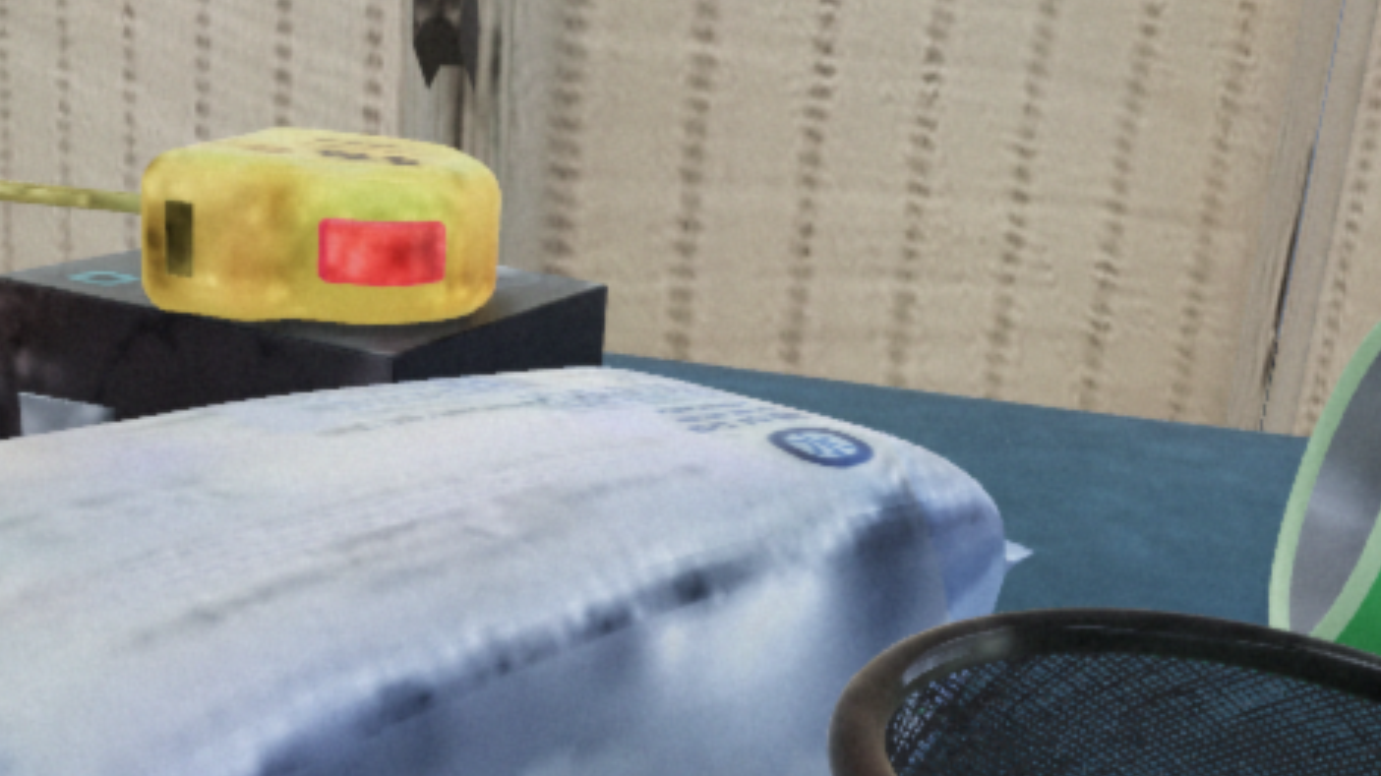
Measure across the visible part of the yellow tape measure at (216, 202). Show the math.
Real size ≈ 3.7 cm
Edge pixels: (213, 315), (218, 142)
Size in pixels = √((218 - 213)² + (315 - 142)²) = 173 px
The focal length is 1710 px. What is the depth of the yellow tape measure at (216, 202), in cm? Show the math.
Depth = focal length × real size / size in pixels = 1710 × 3.7 / 173 = 36.6 cm
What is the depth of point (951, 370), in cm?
89.8
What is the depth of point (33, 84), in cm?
87.3
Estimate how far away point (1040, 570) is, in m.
0.502
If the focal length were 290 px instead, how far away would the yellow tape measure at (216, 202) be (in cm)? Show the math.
Depth = focal length × real size / size in pixels = 290 × 3.7 / 173 = 6.2 cm
